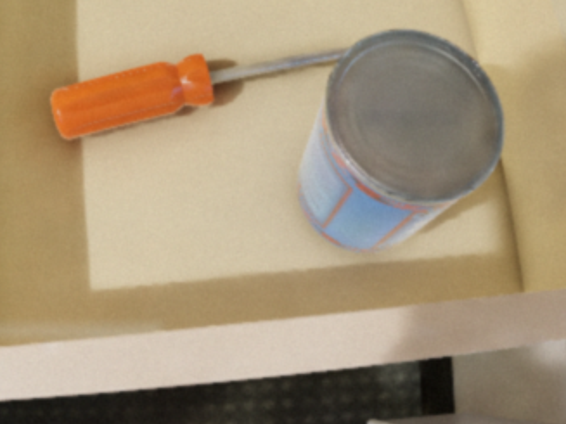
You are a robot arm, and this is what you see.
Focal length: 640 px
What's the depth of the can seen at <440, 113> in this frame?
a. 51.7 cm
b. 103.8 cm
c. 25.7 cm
c
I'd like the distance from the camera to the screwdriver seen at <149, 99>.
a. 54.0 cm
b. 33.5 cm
b
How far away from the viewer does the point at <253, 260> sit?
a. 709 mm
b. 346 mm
b
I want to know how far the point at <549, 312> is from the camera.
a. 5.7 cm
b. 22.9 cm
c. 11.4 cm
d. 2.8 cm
b
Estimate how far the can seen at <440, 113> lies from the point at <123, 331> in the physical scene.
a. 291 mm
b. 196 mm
b
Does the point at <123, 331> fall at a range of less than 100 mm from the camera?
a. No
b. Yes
a
